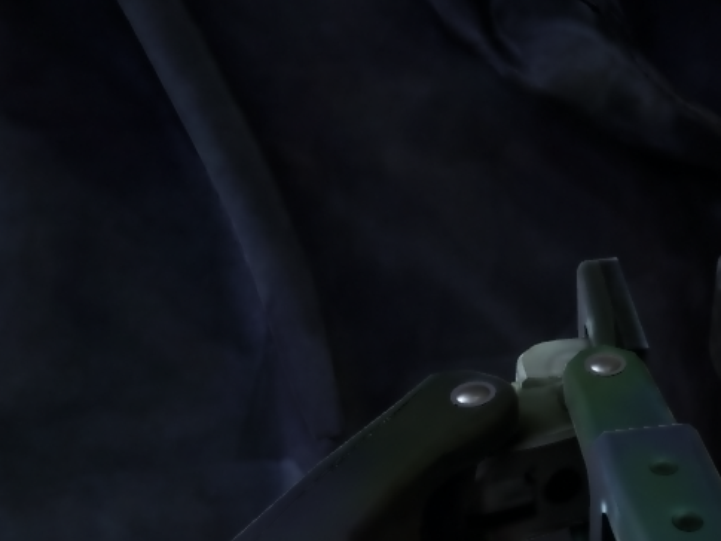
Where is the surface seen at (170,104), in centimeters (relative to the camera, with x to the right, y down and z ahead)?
(-5.9, -5.2, 31.1)

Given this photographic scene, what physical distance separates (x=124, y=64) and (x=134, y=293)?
0.073m

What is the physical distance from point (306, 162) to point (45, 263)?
82 millimetres

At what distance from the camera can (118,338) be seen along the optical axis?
11.59 inches

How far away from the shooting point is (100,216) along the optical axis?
0.289 m

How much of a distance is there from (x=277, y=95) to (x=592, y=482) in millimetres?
220

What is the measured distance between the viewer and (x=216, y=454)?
299mm

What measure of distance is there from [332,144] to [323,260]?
0.041m

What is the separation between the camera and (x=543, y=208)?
0.345 m

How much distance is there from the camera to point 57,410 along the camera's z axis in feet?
0.949

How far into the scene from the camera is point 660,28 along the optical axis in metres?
0.349

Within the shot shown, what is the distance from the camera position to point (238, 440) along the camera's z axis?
30.0 cm

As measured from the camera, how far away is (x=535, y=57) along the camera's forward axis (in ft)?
1.076

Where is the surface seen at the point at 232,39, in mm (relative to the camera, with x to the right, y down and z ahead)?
(-38, -71, 298)

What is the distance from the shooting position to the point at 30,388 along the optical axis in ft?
0.939

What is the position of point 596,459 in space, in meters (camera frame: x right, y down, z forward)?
(0.026, 0.021, 0.099)
